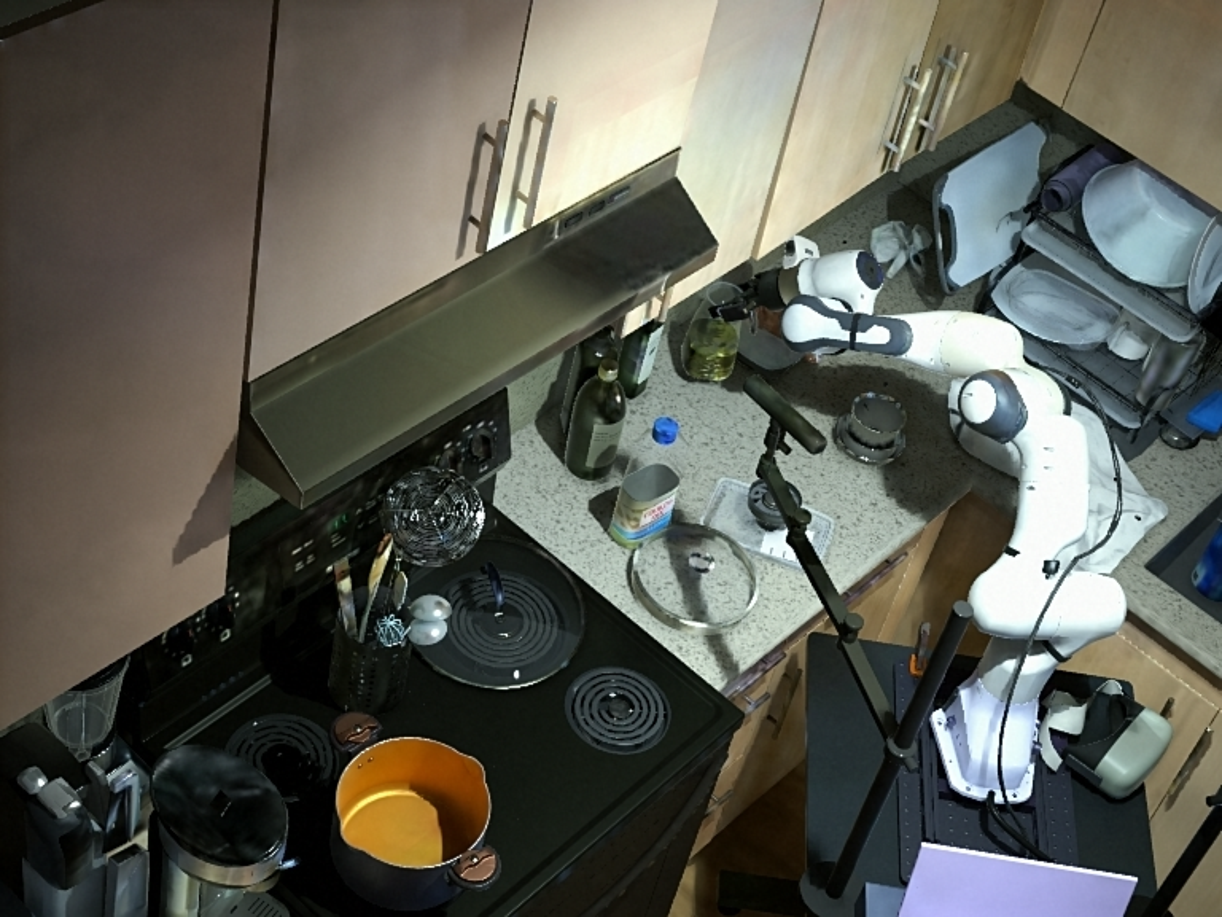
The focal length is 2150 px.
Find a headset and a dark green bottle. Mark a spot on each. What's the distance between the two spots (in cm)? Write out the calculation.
Headset: pixel (1127, 744), depth ≈ 362.6 cm
Dark green bottle: pixel (595, 452), depth ≈ 376.9 cm
Offset in the image plane ≈ 102.4 cm
Depth offset = 376.9 − 362.6 = 14.3 cm
Total distance = √(offset in the image plane² + depth offset²) = √(102.4² + 14.3²) = 103.4 cm
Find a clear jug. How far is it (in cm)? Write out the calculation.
Location: (712, 346)
Edge pixels: (688, 329), (738, 347)
Size in the image = √((738 − 688)² + (347 − 329)²) = 53 px
Real size ≈ 9.7 cm
Depth = focal length × real size / size in the image = 2150 × 9.7 / 53 = 393.5 cm
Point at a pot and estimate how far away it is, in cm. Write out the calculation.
Location: (425, 833)
Edge pixels: (413, 737), (416, 910)
Size in the image = √((416 − 413)² + (910 − 737)²) = 173 px
Real size ≈ 25.2 cm
Depth = focal length × real size / size in the image = 2150 × 25.2 / 173 = 313.2 cm
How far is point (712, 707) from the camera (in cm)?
347.5
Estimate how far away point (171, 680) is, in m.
3.14
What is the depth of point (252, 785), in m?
2.90
